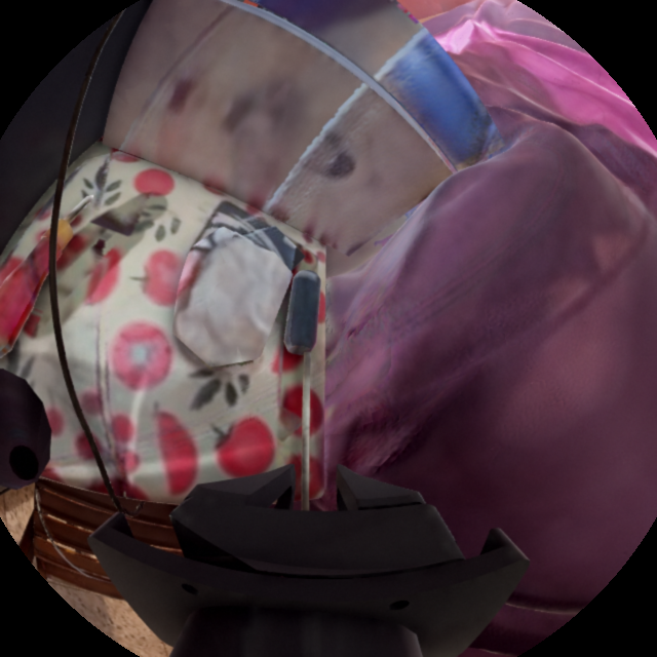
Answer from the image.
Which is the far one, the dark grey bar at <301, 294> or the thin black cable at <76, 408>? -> the dark grey bar
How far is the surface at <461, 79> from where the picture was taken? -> around 101 millimetres
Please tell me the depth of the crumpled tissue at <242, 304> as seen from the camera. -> around 134 millimetres
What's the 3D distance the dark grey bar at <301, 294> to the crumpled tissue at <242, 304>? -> around 55 millimetres
